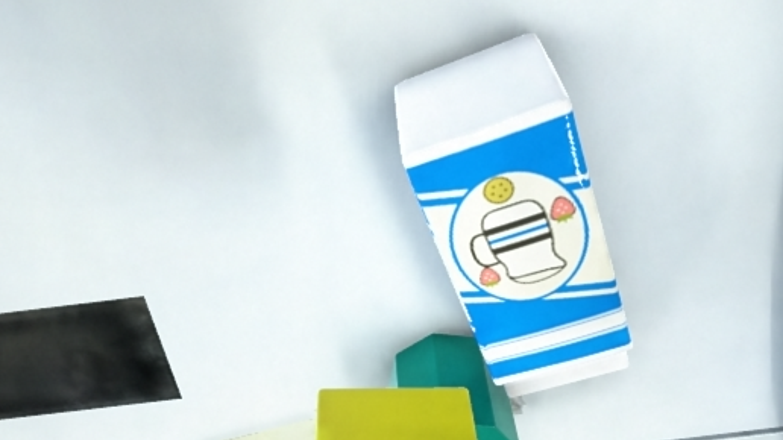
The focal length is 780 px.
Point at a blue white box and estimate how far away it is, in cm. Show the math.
Location: (454, 134)
Edge pixels: (434, 238), (594, 196)
Size in the image = √((594 - 434)² + (238 - 196)²) = 165 px
Real size ≈ 3.8 cm
Depth = focal length × real size / size in the image = 780 × 3.8 / 165 = 18.0 cm
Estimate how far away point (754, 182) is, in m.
0.223
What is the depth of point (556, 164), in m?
0.174
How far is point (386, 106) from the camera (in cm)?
21.0
